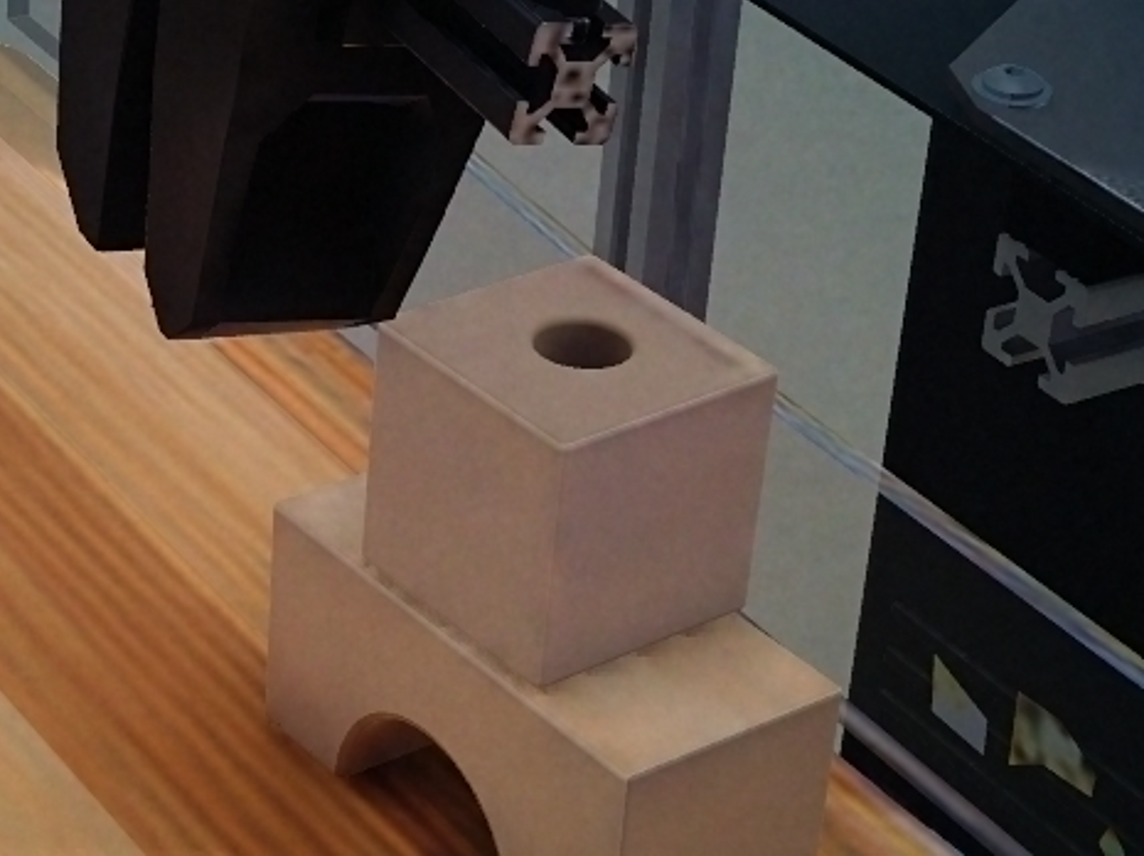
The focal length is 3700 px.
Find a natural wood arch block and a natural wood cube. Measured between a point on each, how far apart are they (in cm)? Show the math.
Natural wood arch block: pixel (709, 763), depth ≈ 37.0 cm
Natural wood cube: pixel (594, 471), depth ≈ 36.4 cm
Gap across the image ≈ 3.2 cm
Depth gap = 37.0 - 36.4 = 0.6 cm
Straight-line distance = √(gap across the image² + depth gap²) = √(3.2² + 0.6²) = 3.3 cm
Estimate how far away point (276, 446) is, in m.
0.471
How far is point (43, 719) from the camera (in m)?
0.416
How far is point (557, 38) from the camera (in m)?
0.287
